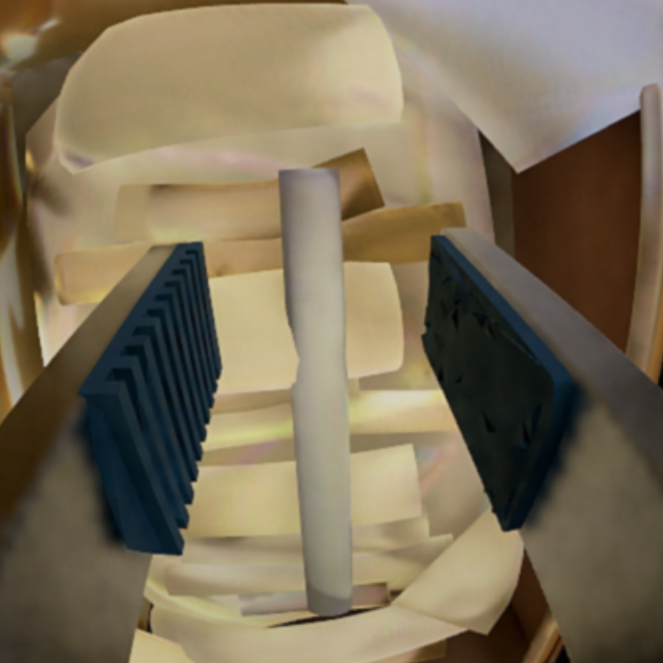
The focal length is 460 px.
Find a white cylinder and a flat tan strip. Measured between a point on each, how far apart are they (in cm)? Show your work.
White cylinder: at (329, 564), depth ≈ 13.2 cm
Flat tan strip: at (223, 202), depth ≈ 12.2 cm
Gap across the image ≈ 11.9 cm
Depth gap = 13.2 - 12.2 = 1.0 cm
Total distance = √(gap across the image² + depth gap²) = √(11.9² + 1.0²) = 11.9 cm
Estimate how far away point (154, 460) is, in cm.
4.3
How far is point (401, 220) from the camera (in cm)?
12.4
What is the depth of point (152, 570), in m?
0.170
